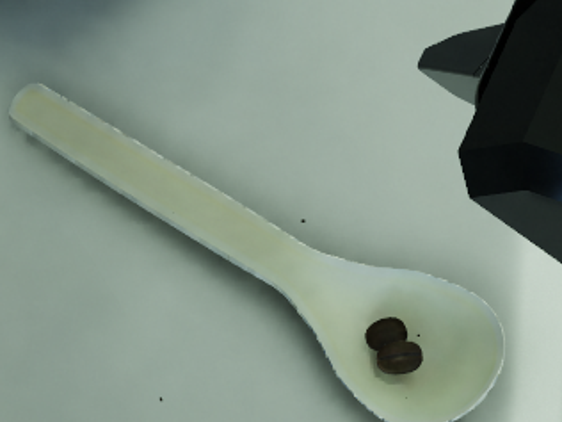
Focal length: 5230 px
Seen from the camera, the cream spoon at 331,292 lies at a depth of 4 feet.
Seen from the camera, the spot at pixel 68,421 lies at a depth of 4 feet.
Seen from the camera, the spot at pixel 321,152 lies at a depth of 4 feet.
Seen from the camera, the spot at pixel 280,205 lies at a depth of 4 feet.
